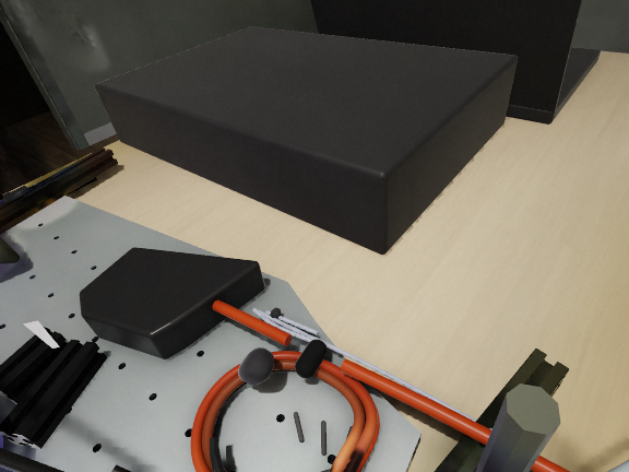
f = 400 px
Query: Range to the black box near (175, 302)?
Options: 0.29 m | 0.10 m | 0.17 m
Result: 0.29 m
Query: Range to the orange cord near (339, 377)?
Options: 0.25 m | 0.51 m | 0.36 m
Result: 0.25 m
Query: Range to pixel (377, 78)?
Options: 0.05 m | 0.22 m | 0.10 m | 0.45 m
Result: 0.45 m
